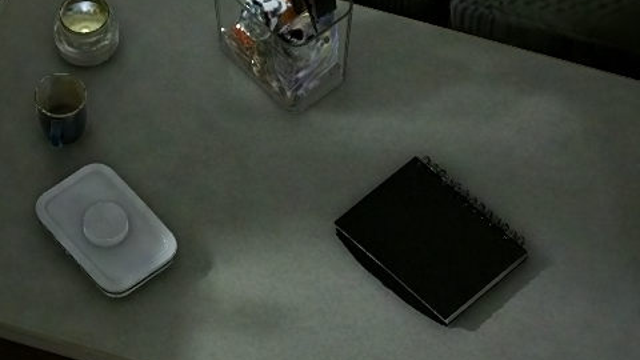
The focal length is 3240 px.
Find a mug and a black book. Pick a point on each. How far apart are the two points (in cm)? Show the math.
Mug: at (54, 94), depth: about 381.6 cm
Black book: at (390, 231), depth: about 371.2 cm
Difference in the image plane: about 42.1 cm
Depth difference = 381.6 - 371.2 = 10.4 cm
Straight-line distance = sqrt(difference in the image plane^2 + depth difference^2) = sqrt(42.1^2 + 10.4^2) = 43.4 cm
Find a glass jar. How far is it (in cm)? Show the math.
Pixel: (96, 34)
Edges: (53, 28), (118, 28)
Size in the image = 118 - 53 = 65 px
Physical size: about 7.8 cm
Distance = focal length * physical size / size in the image = 3240 * 7.8 / 65 = 388.8 cm
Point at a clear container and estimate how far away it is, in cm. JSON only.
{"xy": [274, 72], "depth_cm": 378.3}
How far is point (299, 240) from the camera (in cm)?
373.4
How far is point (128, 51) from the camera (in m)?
3.887
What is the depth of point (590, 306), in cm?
367.7
